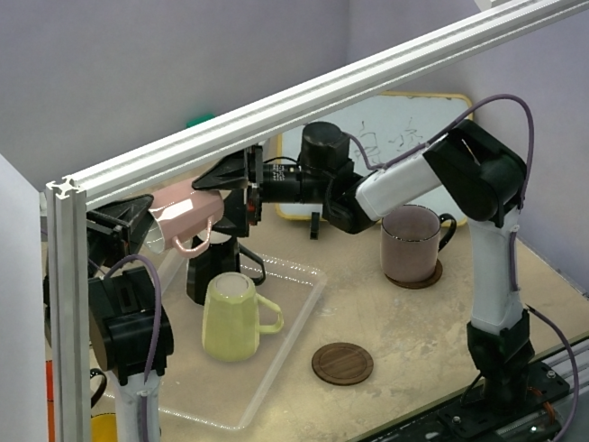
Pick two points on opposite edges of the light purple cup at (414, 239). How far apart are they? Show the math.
True size ≈ 11.8 cm
Edge pixels: (403, 281), (423, 206)
Size in pixels = √((423 - 403)² + (281 - 206)²) = 78 px
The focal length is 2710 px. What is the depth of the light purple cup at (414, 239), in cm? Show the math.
Distance from the camera = focal length · true size / size in pixels = 2710 · 11.8 / 78 = 410.0 cm
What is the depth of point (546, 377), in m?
3.938
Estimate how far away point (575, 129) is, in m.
4.043
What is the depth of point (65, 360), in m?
2.853
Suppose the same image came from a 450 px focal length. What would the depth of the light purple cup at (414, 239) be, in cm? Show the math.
Distance from the camera = focal length · true size / size in pixels = 450 · 11.8 / 78 = 68.1 cm
